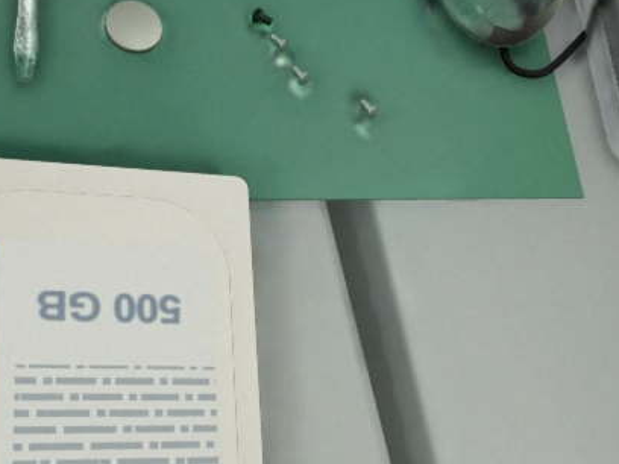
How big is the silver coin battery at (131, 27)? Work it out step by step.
Real size ~ 2.0 cm
Endpoints: (104, 27), (161, 27)
Size in pixels = 161 - 104 = 57 px
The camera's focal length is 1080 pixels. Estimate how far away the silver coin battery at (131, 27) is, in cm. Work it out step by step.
Depth = focal length * real size / size in pixels = 1080 * 2.0 / 57 = 37.9 cm
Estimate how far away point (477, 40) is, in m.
0.416
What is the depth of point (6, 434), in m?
0.287
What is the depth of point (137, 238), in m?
0.319
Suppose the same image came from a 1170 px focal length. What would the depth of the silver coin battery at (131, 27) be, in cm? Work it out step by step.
Depth = focal length * real size / size in pixels = 1170 * 2.0 / 57 = 41.1 cm
